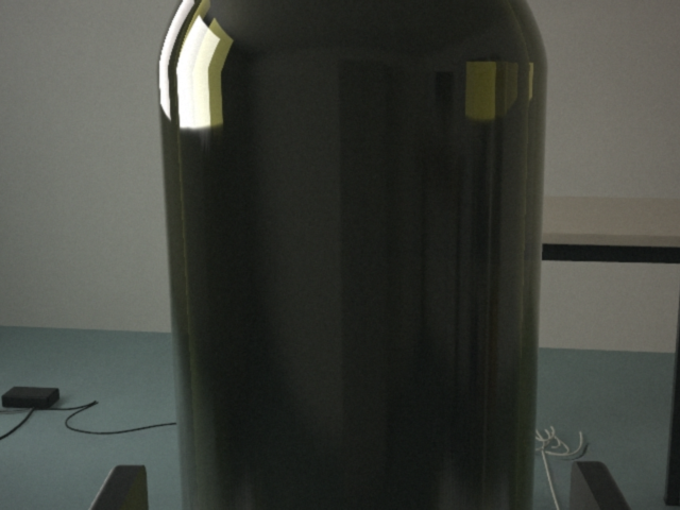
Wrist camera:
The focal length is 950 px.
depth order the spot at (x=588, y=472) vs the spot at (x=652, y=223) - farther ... The spot at (x=652, y=223)
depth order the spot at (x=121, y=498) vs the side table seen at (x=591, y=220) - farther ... The side table seen at (x=591, y=220)
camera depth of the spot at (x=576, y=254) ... 182 cm
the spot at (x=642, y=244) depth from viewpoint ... 175 cm
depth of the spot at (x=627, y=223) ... 186 cm
